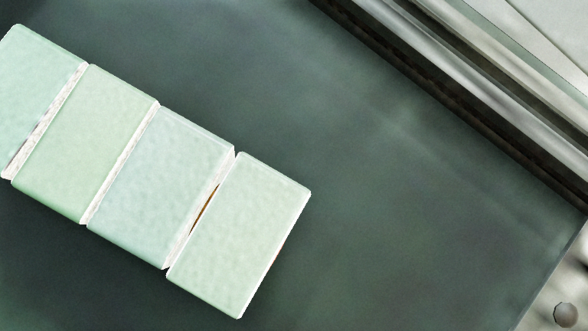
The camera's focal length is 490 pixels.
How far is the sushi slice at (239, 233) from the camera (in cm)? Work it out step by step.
Physical span ≈ 3.7 cm
Opposite edges: (201, 299), (276, 170)
Span in the image = √((276 − 201)² + (299 − 170)²) = 149 px
Distance from the camera = focal length × physical span ÷ span in the image = 490 × 3.7 ÷ 149 = 12.2 cm
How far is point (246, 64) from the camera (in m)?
0.167
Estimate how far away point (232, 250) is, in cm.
12.1
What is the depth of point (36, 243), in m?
0.154
